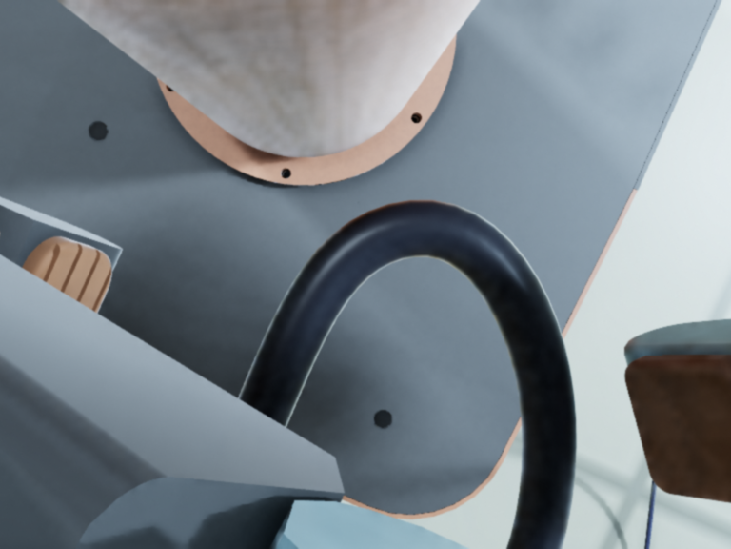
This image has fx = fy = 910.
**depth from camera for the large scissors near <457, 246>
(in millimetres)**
122

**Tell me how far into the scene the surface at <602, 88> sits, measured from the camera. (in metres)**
0.59

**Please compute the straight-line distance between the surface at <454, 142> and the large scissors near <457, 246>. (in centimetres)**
47

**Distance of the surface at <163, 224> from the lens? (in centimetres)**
58

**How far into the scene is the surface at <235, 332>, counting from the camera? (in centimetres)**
59

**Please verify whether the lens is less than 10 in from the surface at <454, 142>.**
no

